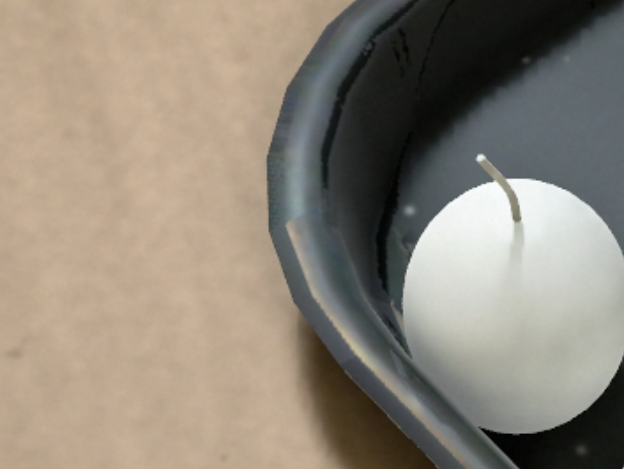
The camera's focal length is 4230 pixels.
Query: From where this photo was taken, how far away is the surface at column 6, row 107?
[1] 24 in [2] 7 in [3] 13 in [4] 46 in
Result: [1]
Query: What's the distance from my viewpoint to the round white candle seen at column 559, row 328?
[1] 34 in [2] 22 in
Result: [2]
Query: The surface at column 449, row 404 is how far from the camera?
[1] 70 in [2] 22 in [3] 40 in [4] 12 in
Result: [2]
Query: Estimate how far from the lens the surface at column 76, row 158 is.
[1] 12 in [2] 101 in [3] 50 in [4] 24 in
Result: [4]
